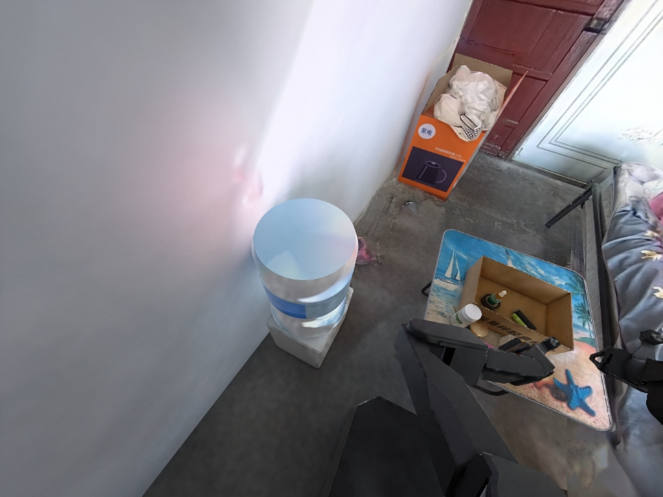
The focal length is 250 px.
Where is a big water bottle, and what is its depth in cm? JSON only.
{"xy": [317, 270], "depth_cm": 55.7}
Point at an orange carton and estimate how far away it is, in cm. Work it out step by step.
Position in the image: (451, 125)
Edge pixels: (426, 102), (484, 139)
Size in pixels = √((484 − 426)² + (139 − 102)²) = 69 px
Real size ≈ 42.7 cm
Distance = focal length × real size / size in pixels = 250 × 42.7 / 69 = 154.7 cm
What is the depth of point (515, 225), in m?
1.748
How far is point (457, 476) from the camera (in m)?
0.288
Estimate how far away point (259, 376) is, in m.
1.120
